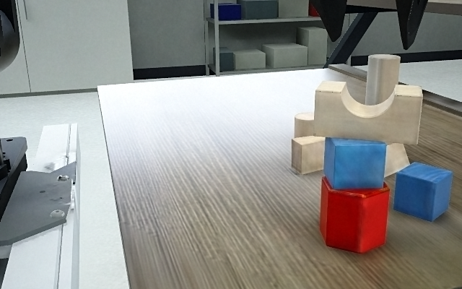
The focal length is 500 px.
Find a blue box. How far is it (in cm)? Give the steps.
Pixel: (351, 170)
Endpoints: (324, 162), (384, 167)
Apparent size = sqrt((384 - 324)**2 + (167 - 162)**2) = 60 px
True size ~ 3.9 cm
Distance from the camera = focal length * true size / apparent size = 500 * 3.9 / 60 = 32.5 cm
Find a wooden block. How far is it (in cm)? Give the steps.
Pixel: (403, 126)
Endpoints: (314, 109), (420, 115)
Apparent size = sqrt((420 - 314)**2 + (115 - 109)**2) = 106 px
True size ~ 6.1 cm
Distance from the camera = focal length * true size / apparent size = 500 * 6.1 / 106 = 28.8 cm
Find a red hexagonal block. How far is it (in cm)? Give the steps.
Pixel: (338, 216)
Endpoints: (319, 212), (387, 218)
Apparent size = sqrt((387 - 319)**2 + (218 - 212)**2) = 68 px
True size ~ 4.3 cm
Distance from the camera = focal length * true size / apparent size = 500 * 4.3 / 68 = 31.6 cm
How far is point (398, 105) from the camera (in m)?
0.290
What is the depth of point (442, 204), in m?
0.356
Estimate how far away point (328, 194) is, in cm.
30.9
